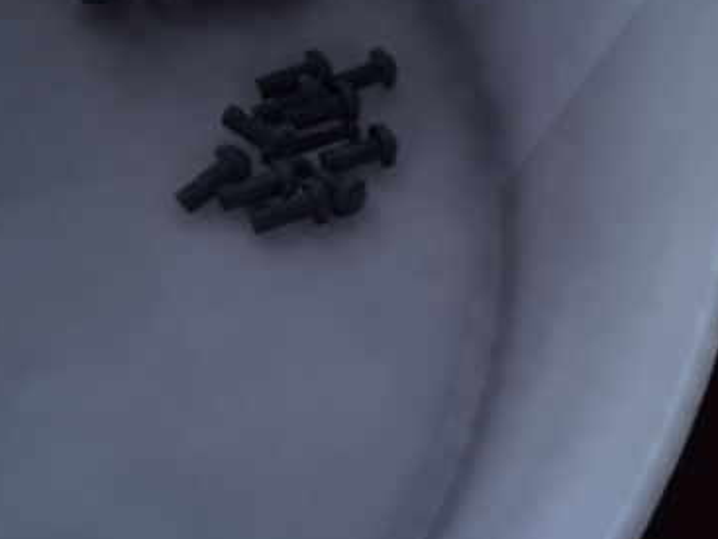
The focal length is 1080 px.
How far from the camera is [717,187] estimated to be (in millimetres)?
76

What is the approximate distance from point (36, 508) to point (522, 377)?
0.161 feet

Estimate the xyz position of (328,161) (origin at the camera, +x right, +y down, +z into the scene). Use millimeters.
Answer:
(-4, -13, 124)

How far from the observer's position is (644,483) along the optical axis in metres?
0.065

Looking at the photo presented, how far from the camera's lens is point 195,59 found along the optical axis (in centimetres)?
13.0

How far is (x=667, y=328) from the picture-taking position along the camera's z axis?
75mm

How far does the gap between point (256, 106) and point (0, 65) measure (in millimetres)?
30

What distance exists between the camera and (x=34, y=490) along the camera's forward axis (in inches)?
4.24

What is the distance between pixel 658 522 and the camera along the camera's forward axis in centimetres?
20.1

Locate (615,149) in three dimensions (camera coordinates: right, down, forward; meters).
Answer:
(0.024, -0.011, 0.099)

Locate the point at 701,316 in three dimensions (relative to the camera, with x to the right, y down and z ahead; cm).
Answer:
(2.2, 0.3, 7.0)

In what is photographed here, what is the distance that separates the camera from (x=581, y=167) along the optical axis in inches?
4.18

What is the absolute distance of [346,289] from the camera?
0.121 meters

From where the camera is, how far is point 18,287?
0.115 m
